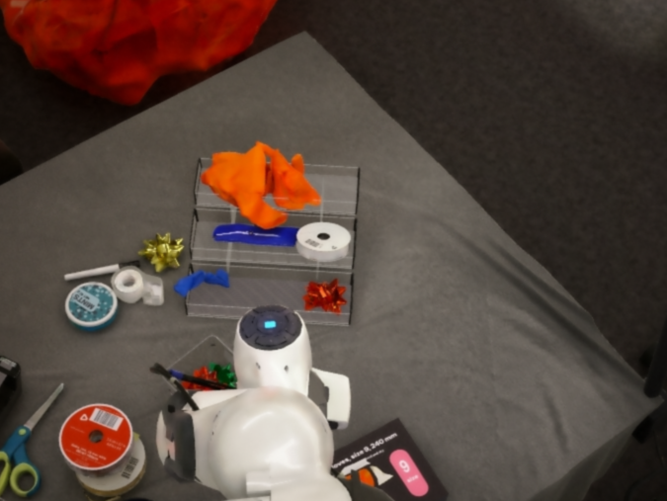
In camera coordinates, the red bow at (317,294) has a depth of 1.9 m.
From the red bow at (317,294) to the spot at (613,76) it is 1.6 m.
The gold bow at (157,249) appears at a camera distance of 1.9 m.
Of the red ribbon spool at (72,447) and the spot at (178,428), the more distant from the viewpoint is the red ribbon spool at (72,447).
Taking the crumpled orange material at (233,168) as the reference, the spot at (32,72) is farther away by 1.2 m.
